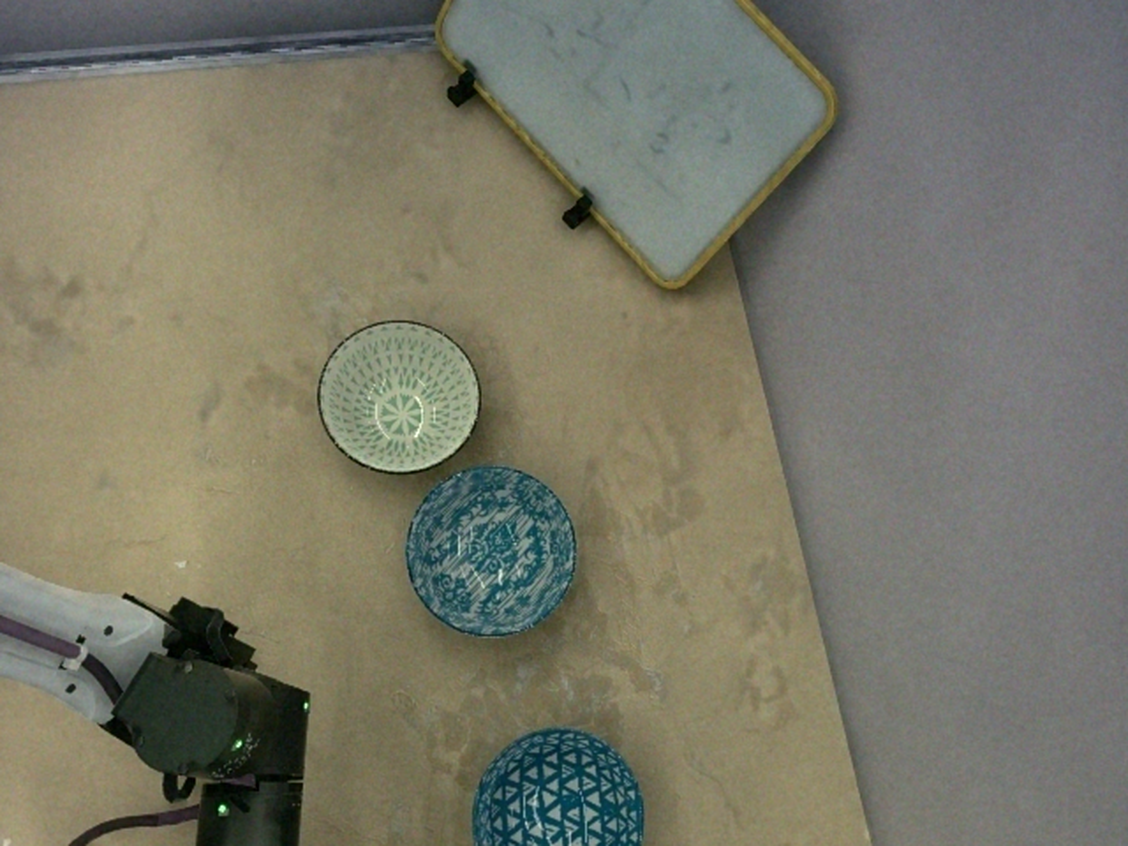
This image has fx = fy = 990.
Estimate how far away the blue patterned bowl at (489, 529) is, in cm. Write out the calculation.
Physical size ≈ 11.9 cm
Opposite edges: (414, 590), (567, 513)
Apparent size = √((567 - 414)² + (590 - 513)²) = 171 px
Depth = focal length × physical size / apparent size = 990 × 11.9 / 171 = 68.9 cm
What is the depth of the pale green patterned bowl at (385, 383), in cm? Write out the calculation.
Physical size ≈ 11.8 cm
Opposite edges: (317, 397), (481, 397)
Apparent size = 481 - 317 = 164 px
Depth = focal length × physical size / apparent size = 990 × 11.8 / 164 = 71.2 cm
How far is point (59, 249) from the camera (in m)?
0.77
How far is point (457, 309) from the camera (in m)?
0.81
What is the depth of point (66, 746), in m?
0.69
